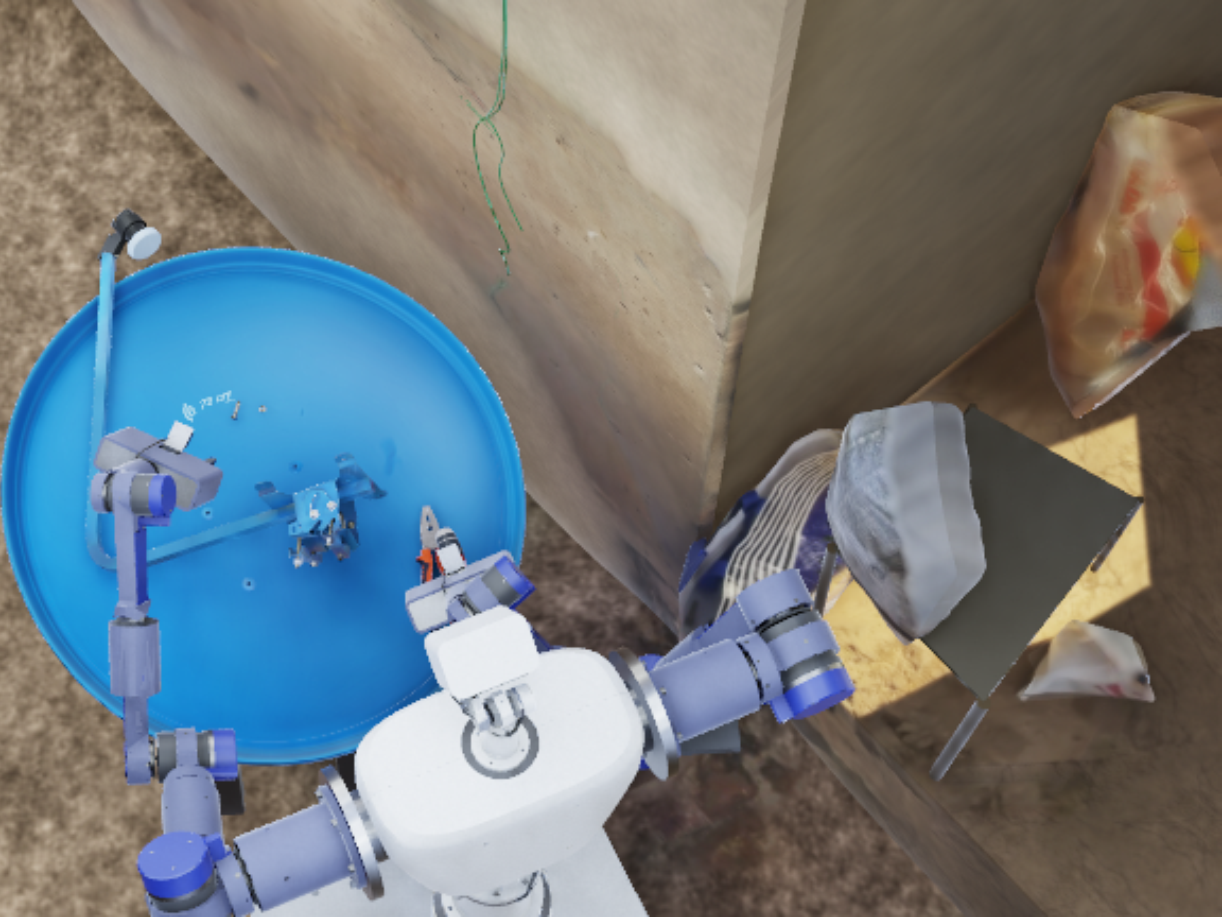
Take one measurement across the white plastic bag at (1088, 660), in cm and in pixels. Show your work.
Physical span ~ 17.7 cm
Opposite edges: (1029, 659), (1145, 661)
Span in the image = sqrt((1145 - 1029)**2 + (661 - 659)**2) = 116 px
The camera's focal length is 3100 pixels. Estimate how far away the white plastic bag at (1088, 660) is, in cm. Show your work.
Distance from the camera = focal length * physical span / span in the image = 3100 * 17.7 / 116 = 473.0 cm
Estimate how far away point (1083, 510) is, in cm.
457.4
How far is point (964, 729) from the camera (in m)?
4.54
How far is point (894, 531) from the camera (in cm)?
440.9
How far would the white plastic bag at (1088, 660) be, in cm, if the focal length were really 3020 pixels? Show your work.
Distance from the camera = focal length * physical span / span in the image = 3020 * 17.7 / 116 = 460.8 cm
